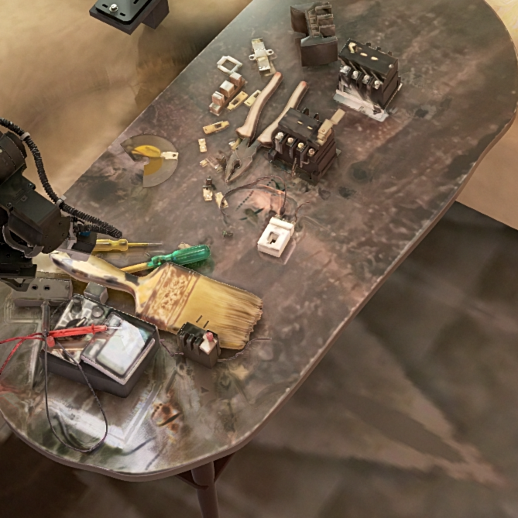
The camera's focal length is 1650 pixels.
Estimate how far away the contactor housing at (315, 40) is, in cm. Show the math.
Real span ≈ 9.9 cm
Opposite edges: (309, 3), (319, 65)
Apparent span = √((319 − 309)² + (65 − 3)²) = 63 px
Distance = focal length × real span ÷ apparent span = 1650 × 9.9 ÷ 63 = 259.3 cm
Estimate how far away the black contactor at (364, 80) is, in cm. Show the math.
Real span ≈ 10.2 cm
Opposite edges: (353, 108), (379, 47)
Apparent span = √((379 − 353)² + (108 − 47)²) = 66 px
Distance = focal length × real span ÷ apparent span = 1650 × 10.2 ÷ 66 = 255.0 cm
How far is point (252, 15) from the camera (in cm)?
265.6
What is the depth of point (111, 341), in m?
2.290
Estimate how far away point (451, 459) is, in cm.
281.2
